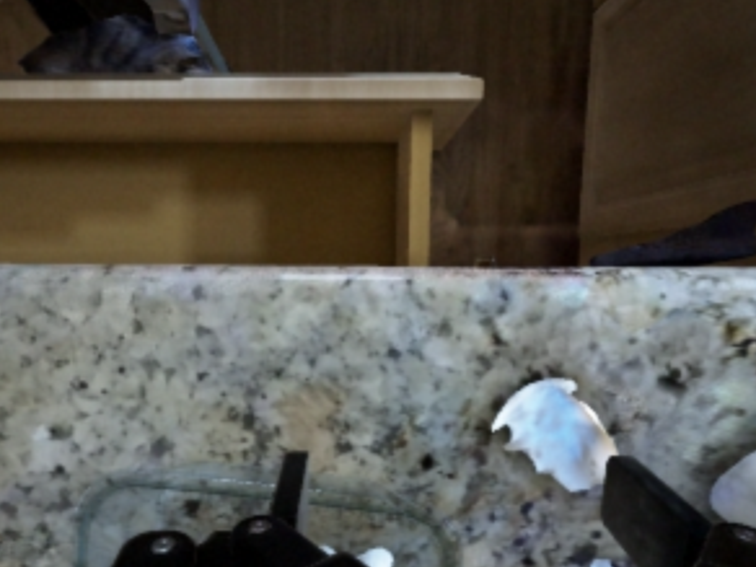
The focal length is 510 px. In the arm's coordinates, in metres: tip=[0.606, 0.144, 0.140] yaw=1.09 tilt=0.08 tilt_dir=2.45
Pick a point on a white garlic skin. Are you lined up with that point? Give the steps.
White garlic skin: pixel (565, 449)
Going straight down, the gripper lands at: (409, 389)
Offset right in the picture ≈ 0.081 m
Offset up in the picture ≈ -0.031 m
Picture right, in the arm's axes = (cos(yaw), sin(yaw)) = (cos(1.09), sin(1.09)) = (0.462, 0.887)
Picture up, in the arm's axes = (-sin(yaw), cos(yaw)) = (-0.887, 0.462)
Move = offset right × picture right + offset up × picture up = 0.081 × (0.462, 0.887) + (-0.031) × (-0.887, 0.462) = (0.065, 0.058) m
Target = tip + move = (0.606, 0.144) + (0.065, 0.058) = (0.671, 0.202) m
Length of the move = √(0.065² + 0.058²) = 0.087 m
Lined up (within 0.02 m)? 0.087 ≥ 0.02, so no
